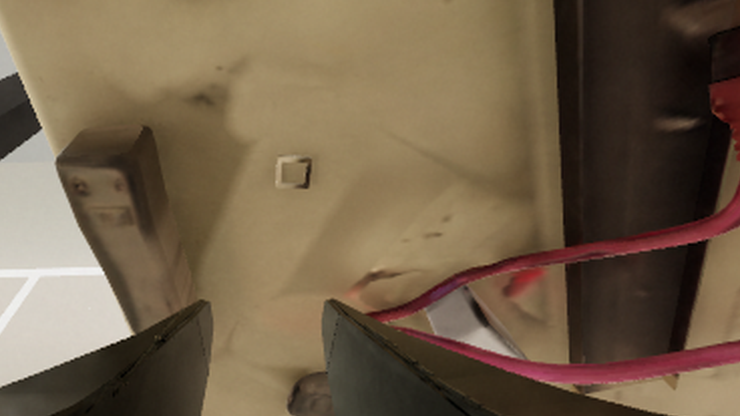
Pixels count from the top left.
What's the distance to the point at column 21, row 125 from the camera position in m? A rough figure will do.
0.34
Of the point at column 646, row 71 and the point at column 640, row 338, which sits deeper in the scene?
point at column 640, row 338
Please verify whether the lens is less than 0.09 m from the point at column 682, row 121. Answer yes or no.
no
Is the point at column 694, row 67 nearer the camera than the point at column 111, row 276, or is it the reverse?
point at column 111, row 276
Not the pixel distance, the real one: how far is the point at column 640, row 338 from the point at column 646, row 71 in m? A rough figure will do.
0.15
